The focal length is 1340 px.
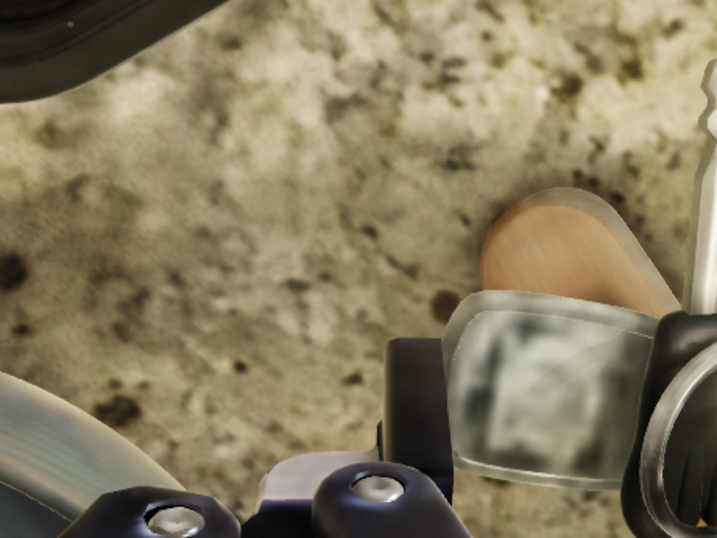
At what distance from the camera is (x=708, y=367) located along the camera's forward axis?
0.150 meters

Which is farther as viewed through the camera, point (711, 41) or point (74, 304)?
point (74, 304)

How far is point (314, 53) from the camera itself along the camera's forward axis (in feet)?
0.837

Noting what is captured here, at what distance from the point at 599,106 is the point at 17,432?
0.398ft

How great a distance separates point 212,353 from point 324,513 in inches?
6.34

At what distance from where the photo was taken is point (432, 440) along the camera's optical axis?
137 mm

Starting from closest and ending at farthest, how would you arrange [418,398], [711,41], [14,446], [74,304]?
[418,398] < [14,446] < [711,41] < [74,304]

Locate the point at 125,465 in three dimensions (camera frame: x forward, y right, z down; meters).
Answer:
(0.236, -0.040, 0.034)

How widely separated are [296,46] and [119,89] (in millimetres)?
35

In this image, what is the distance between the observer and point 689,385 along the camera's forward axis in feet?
0.489

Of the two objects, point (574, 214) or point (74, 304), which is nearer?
point (574, 214)

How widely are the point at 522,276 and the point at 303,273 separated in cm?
4.5

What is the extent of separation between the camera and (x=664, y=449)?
0.150 metres

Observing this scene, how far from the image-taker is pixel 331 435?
0.283 m

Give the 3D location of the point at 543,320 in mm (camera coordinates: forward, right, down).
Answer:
(160, 22, 6)

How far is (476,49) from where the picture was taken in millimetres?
253

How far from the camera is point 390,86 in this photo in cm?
25.6
